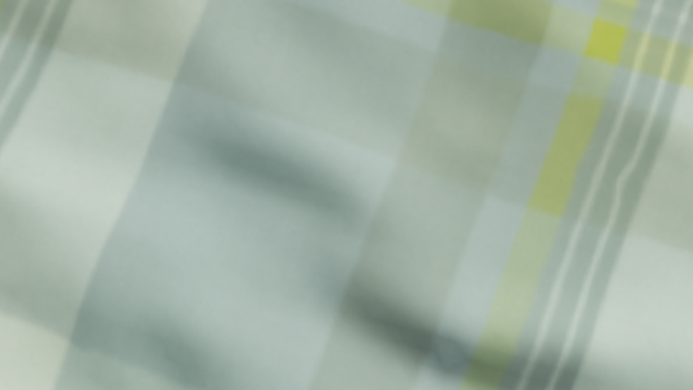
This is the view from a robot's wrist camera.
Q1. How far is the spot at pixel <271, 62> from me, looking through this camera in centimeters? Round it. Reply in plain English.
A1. From the look of it, the spot at pixel <271, 62> is 21 cm from the camera.

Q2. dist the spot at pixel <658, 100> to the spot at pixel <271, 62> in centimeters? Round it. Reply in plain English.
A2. The Euclidean distance from the spot at pixel <658, 100> to the spot at pixel <271, 62> measures 6 cm.

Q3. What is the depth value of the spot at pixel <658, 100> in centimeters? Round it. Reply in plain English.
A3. The photo places the spot at pixel <658, 100> at a depth of 21 cm.

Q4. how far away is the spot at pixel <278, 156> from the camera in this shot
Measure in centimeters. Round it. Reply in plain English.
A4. The photo places the spot at pixel <278, 156> at a depth of 21 cm.

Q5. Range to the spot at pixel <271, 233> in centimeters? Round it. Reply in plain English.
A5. The photo places the spot at pixel <271, 233> at a depth of 21 cm.

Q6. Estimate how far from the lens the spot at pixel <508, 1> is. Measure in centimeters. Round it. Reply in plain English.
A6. The spot at pixel <508, 1> lies at roughly 21 cm from the camera.

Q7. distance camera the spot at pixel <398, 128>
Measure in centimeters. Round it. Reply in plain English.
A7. From where the picture was taken, the spot at pixel <398, 128> is about 21 cm away.

